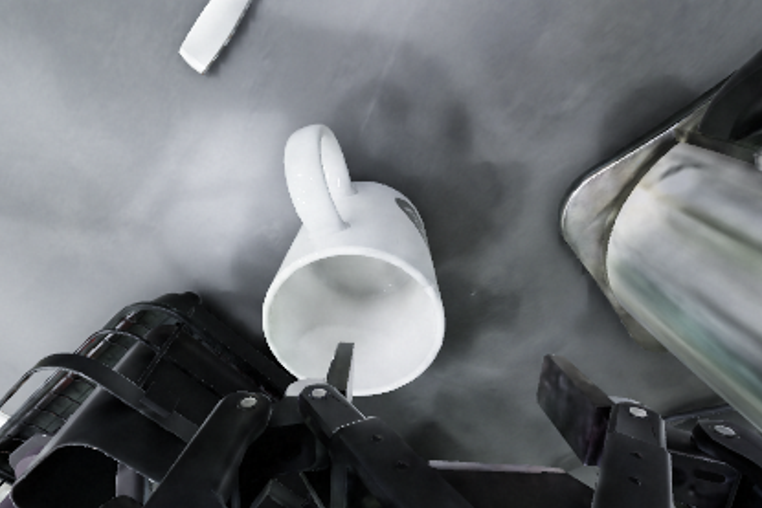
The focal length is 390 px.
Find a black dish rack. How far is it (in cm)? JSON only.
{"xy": [133, 397], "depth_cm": 19.1}
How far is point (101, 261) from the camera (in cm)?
29.6
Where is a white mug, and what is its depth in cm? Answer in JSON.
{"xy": [393, 310], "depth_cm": 26.0}
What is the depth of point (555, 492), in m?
0.08
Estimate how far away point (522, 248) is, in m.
0.28
